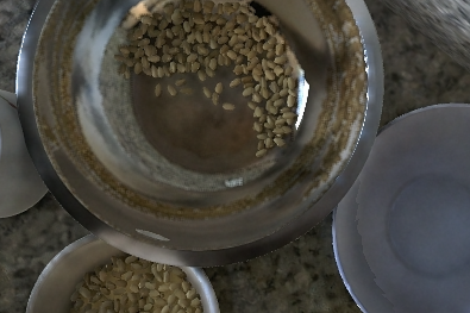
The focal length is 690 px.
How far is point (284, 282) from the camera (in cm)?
52.3
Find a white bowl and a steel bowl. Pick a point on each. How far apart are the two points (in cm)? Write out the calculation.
White bowl: at (464, 277), depth ≈ 51.5 cm
Steel bowl: at (123, 174), depth ≈ 50.6 cm
Offset in the image plane ≈ 26.5 cm
Depth offset = 51.5 − 50.6 = 0.9 cm
Total distance = √(offset in the image plane² + depth offset²) = √(26.5² + 0.9²) = 26.5 cm
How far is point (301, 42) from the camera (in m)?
0.518
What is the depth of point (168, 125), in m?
0.529
